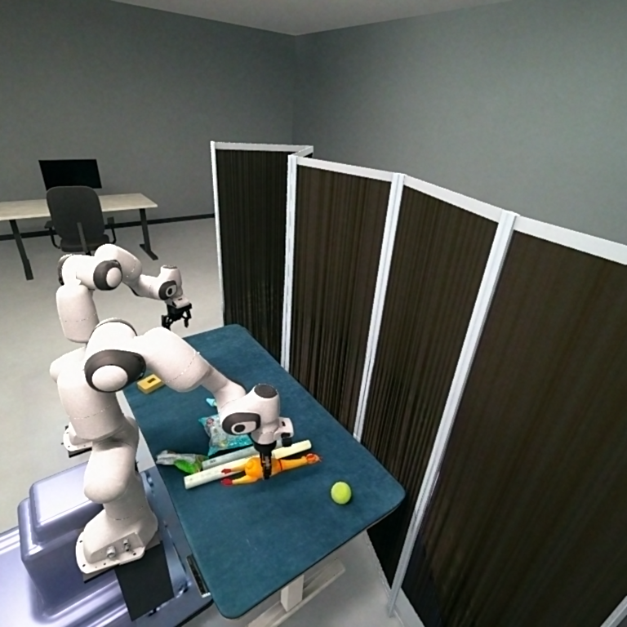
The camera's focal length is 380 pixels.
When pixel <152, 282> and pixel <271, 566> are compared by camera distance, the farther is pixel <152, 282>.
When pixel <329, 167> and the yellow rubber chicken at <250, 468> are compared by camera distance, the farther is pixel <329, 167>.
When pixel <478, 338> and pixel <320, 338> are compared by camera distance, the farther is pixel <320, 338>.
When pixel <588, 334> and pixel <341, 497> are compared by camera distance, the farther is pixel <341, 497>.
The estimated distance from pixel <588, 334> to the yellow rubber chicken at <250, 468> is 1.00 meters.
